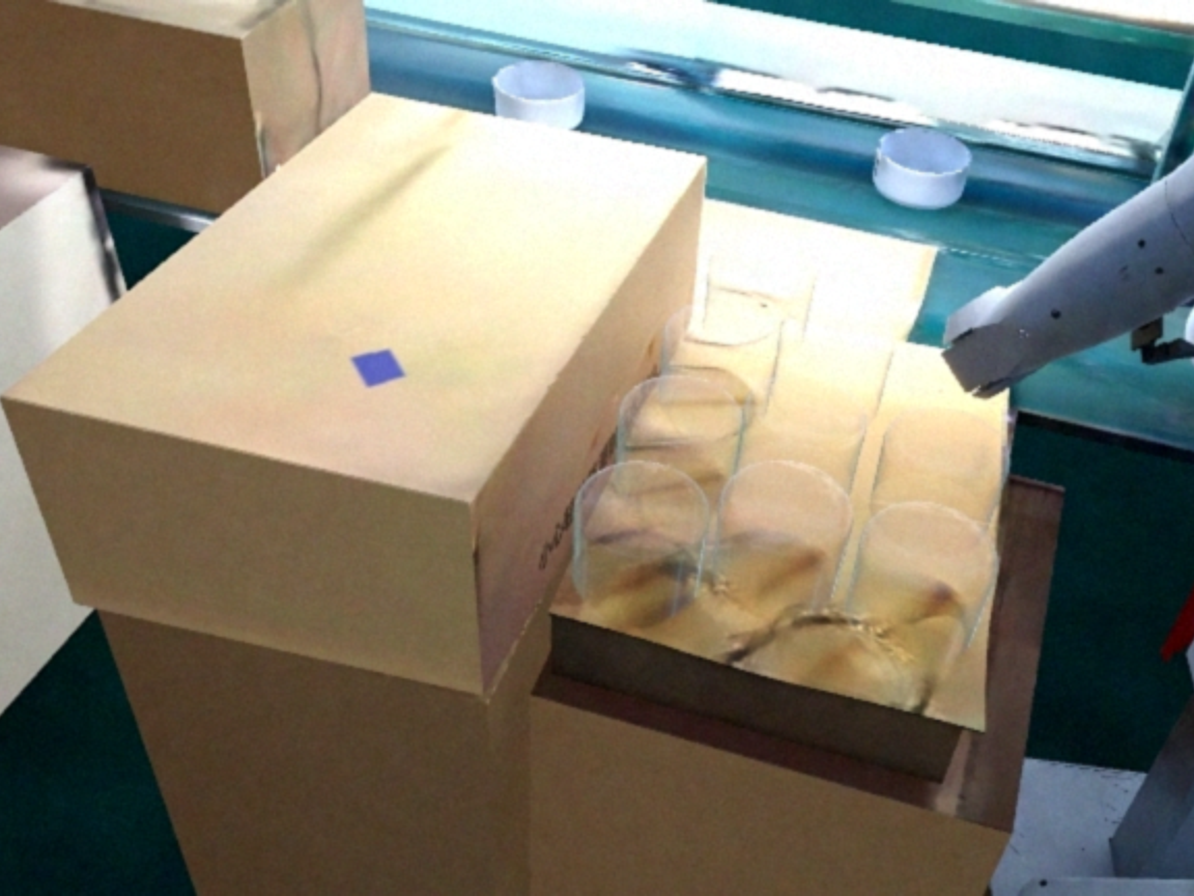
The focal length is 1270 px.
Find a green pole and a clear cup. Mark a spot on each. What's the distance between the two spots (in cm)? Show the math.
Green pole: pixel (1172, 152), depth ≈ 201.0 cm
Clear cup: pixel (782, 502), depth ≈ 150.4 cm
Offset across the image ≈ 84.7 cm
Depth offset = 201.0 - 150.4 = 50.6 cm
Total distance = √(offset across the image² + depth offset²) = √(84.7² + 50.6²) = 98.7 cm
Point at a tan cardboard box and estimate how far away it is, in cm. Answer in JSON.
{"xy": [303, 502], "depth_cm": 130.0}
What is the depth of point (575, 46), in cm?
270.7
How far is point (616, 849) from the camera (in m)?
1.76
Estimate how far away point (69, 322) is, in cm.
213.3
